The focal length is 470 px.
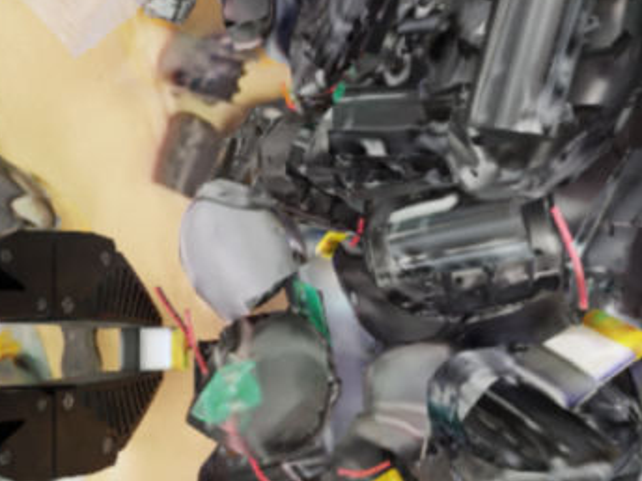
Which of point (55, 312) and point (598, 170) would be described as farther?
point (598, 170)

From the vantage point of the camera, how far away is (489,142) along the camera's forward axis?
0.140 m

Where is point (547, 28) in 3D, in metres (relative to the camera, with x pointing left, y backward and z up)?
(-0.052, -0.117, 0.047)

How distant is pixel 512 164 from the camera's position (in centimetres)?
13.6

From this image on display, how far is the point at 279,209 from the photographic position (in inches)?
7.65

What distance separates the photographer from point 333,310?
8.09 inches

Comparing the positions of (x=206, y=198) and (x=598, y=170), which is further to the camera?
(x=206, y=198)

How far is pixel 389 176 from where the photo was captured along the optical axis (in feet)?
0.474

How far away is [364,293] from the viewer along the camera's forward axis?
0.189m

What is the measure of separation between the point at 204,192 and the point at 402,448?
13.0cm

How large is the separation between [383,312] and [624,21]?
4.45 inches

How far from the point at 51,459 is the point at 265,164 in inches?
5.10

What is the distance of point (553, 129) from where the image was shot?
0.120m

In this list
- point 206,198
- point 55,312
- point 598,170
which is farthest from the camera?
point 206,198

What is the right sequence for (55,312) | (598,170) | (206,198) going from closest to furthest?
(55,312) < (598,170) < (206,198)

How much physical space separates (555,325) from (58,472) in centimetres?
16.0

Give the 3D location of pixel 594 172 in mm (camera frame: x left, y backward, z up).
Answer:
(-89, -159, 20)

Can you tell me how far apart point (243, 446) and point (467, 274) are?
0.095 meters

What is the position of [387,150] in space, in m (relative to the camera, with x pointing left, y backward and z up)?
(-0.020, -0.146, 0.025)

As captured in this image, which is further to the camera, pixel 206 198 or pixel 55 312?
pixel 206 198

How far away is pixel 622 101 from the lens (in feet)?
0.380

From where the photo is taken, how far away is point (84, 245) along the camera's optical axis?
5.74 inches

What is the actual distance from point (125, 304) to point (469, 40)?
0.141 meters
